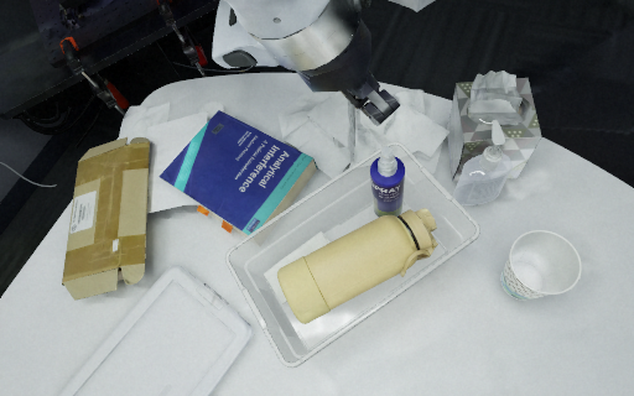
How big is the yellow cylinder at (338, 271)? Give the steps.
True size ≈ 21.1 cm
Edge pixels: (286, 299), (413, 234)
Size in the image = √((413 − 286)² + (299 − 234)²) = 143 px
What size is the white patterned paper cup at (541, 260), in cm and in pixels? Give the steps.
True size ≈ 8.9 cm
Edge pixels: (541, 230), (541, 296)
Size in the image = 296 − 230 = 66 px
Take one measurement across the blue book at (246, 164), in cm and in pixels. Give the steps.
True size ≈ 19.2 cm
Edge pixels: (204, 214), (271, 137)
Size in the image = √((271 − 204)² + (214 − 137)²) = 102 px
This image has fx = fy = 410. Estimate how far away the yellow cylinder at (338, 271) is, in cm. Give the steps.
Distance from the camera = focal length × true size / size in the image = 410 × 21.1 / 143 = 60.5 cm
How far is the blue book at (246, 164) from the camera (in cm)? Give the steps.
Distance from the camera = focal length × true size / size in the image = 410 × 19.2 / 102 = 77.2 cm
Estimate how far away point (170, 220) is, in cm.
78.8
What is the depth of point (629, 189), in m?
0.672
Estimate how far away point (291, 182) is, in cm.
73.2
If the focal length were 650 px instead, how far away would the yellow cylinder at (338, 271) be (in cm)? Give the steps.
Distance from the camera = focal length × true size / size in the image = 650 × 21.1 / 143 = 95.9 cm
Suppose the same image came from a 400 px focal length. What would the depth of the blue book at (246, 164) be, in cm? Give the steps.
Distance from the camera = focal length × true size / size in the image = 400 × 19.2 / 102 = 75.3 cm
